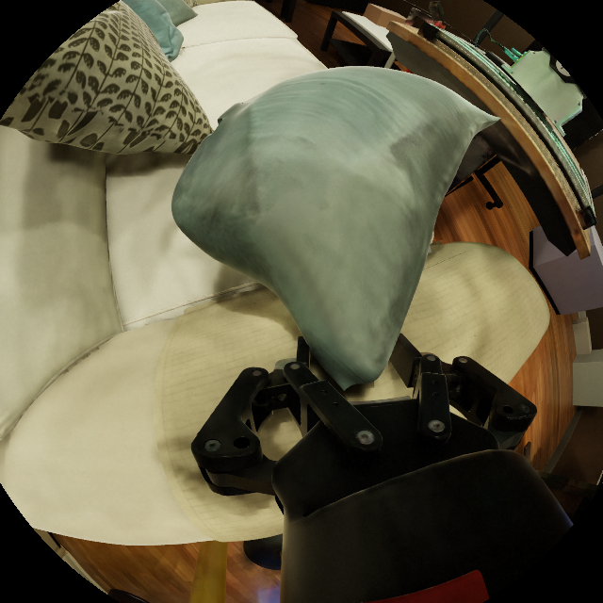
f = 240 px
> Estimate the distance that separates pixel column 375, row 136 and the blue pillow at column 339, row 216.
7.1 centimeters
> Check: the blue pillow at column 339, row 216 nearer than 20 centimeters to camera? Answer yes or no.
Yes
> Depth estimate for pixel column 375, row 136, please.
12.9 centimeters
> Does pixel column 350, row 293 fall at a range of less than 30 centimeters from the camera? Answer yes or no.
Yes
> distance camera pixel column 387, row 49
74.6 centimeters
